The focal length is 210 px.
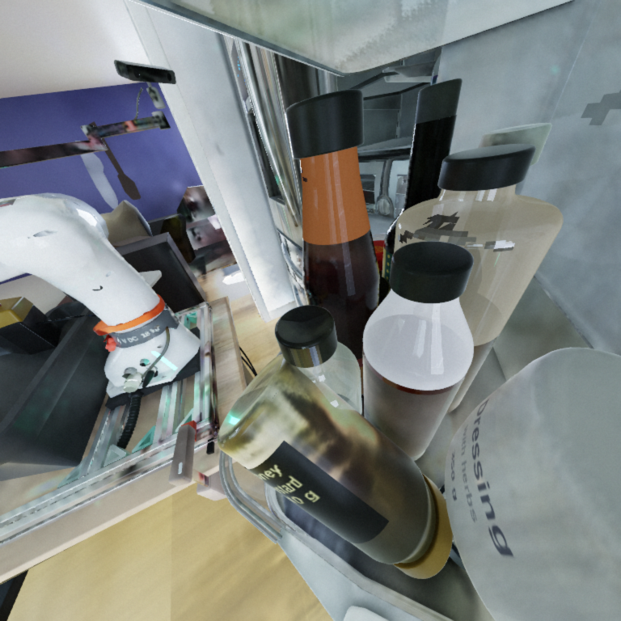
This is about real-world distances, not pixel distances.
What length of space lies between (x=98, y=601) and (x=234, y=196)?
1859 mm

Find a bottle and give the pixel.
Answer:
[407,336]

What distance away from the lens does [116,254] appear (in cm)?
36.9

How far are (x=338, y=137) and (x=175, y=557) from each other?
138.2cm

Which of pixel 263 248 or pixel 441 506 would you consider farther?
pixel 263 248

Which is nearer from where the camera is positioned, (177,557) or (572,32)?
(572,32)

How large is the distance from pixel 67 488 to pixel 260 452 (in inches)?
21.67

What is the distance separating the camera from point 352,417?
0.383 ft

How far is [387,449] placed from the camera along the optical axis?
0.119 m

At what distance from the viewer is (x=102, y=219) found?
1.328 feet

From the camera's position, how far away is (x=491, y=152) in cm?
9.5

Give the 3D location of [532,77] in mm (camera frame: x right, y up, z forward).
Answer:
(197, 208, 183)

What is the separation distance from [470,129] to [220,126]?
1.307 metres

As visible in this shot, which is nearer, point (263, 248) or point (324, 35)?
point (324, 35)

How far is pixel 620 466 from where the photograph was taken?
0.047 meters

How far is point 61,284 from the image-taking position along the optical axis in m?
0.328

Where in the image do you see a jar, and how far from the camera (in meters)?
(344, 487), 0.098 meters

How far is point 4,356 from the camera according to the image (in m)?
0.487

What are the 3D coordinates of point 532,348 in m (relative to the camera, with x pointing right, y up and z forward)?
(0.194, -0.033, 0.179)
